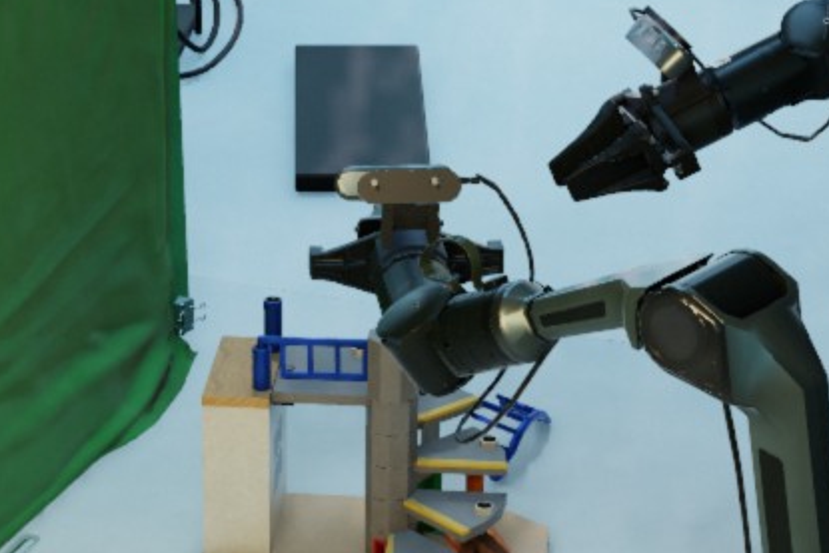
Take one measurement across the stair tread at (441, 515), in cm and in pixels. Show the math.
True size ~ 11.0 cm
Opposite edges: (365, 512), (501, 518)
Size in pixels = sqrt((501 - 365)**2 + (518 - 512)**2) = 136 px
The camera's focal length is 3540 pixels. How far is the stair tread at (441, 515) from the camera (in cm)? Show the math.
Distance = focal length * true size / size in pixels = 3540 * 11.0 / 136 = 286.3 cm
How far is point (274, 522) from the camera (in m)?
2.844
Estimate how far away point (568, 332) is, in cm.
240.1
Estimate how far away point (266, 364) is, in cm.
277.3
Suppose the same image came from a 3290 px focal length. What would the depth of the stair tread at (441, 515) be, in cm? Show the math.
Distance = focal length * true size / size in pixels = 3290 * 11.0 / 136 = 266.1 cm
